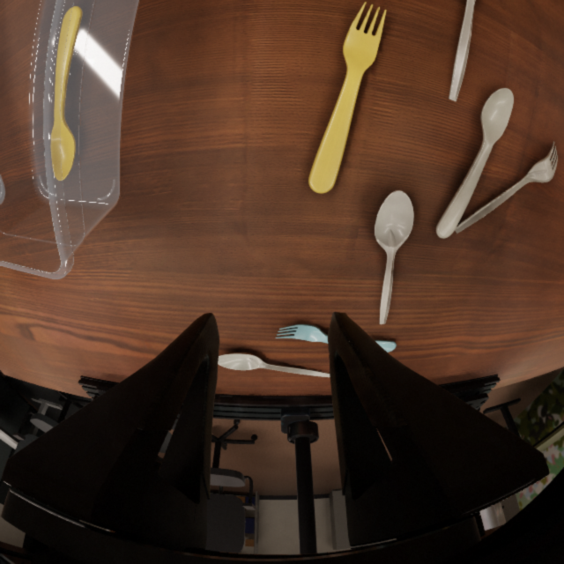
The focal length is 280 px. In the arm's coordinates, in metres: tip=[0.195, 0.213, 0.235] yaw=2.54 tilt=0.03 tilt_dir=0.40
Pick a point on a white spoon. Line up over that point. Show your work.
White spoon: pixel (399, 207)
Where the gripper would land: (277, 189)
Error right in the picture ≈ 0.104 m
Error up in the picture ≈ -0.009 m
Picture right, in the arm's axes = (cos(yaw), sin(yaw)) = (cos(2.54), sin(2.54)) = (-0.824, 0.566)
Picture up, in the arm's axes = (-sin(yaw), cos(yaw)) = (-0.566, -0.824)
Move = error right × picture right + error up × picture up = 0.104 × (-0.824, 0.566) + (-0.009) × (-0.566, -0.824) = (-0.081, 0.066) m
Goal = tip + move = (0.195, 0.213) + (-0.081, 0.066) = (0.114, 0.279) m
Distance to move = √((-0.081)² + 0.066²) = 0.104 m
Lined up to begin with (within 0.02 m)? 0.104 ≥ 0.02, so no
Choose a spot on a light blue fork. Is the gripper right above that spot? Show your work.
Light blue fork: pixel (318, 335)
Where the gripper would land: (277, 189)
Error right in the picture ≈ 0.047 m
Error up in the picture ≈ -0.166 m
Picture right, in the arm's axes = (cos(yaw), sin(yaw)) = (cos(2.54), sin(2.54)) = (-0.824, 0.566)
Picture up, in the arm's axes = (-sin(yaw), cos(yaw)) = (-0.566, -0.824)
Move = error right × picture right + error up × picture up = 0.047 × (-0.824, 0.566) + (-0.166) × (-0.566, -0.824) = (0.055, 0.163) m
Goal = tip + move = (0.195, 0.213) + (0.055, 0.163) = (0.250, 0.376) m
Distance to move = √(0.055² + 0.163²) = 0.172 m
Lined up (within 0.02 m)? 0.172 ≥ 0.02, so no
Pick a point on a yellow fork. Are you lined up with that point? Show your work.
Yellow fork: pixel (331, 148)
Where the gripper would land: (277, 189)
Error right in the picture ≈ 0.040 m
Error up in the picture ≈ 0.037 m
Picture right, in the arm's axes = (cos(yaw), sin(yaw)) = (cos(2.54), sin(2.54)) = (-0.824, 0.566)
Picture up, in the arm's axes = (-sin(yaw), cos(yaw)) = (-0.566, -0.824)
Move = error right × picture right + error up × picture up = 0.040 × (-0.824, 0.566) + 0.037 × (-0.566, -0.824) = (-0.054, -0.008) m
Goal = tip + move = (0.195, 0.213) + (-0.054, -0.008) = (0.141, 0.205) m
Distance to move = √((-0.054)² + (-0.008)²) = 0.055 m
Lined up (within 0.02 m)? 0.055 ≥ 0.02, so no
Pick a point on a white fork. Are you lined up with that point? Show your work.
White fork: pixel (542, 168)
Where the gripper would land: (277, 189)
Error right in the picture ≈ 0.261 m
Error up in the picture ≈ 0.058 m
Picture right, in the arm's axes = (cos(yaw), sin(yaw)) = (cos(2.54), sin(2.54)) = (-0.824, 0.566)
Picture up, in the arm's axes = (-sin(yaw), cos(yaw)) = (-0.566, -0.824)
Move = error right × picture right + error up × picture up = 0.261 × (-0.824, 0.566) + 0.058 × (-0.566, -0.824) = (-0.248, 0.100) m
Goal = tip + move = (0.195, 0.213) + (-0.248, 0.100) = (-0.053, 0.313) m
Distance to move = √((-0.248)² + 0.100²) = 0.267 m
Lined up (within 0.02 m)? 0.267 ≥ 0.02, so no
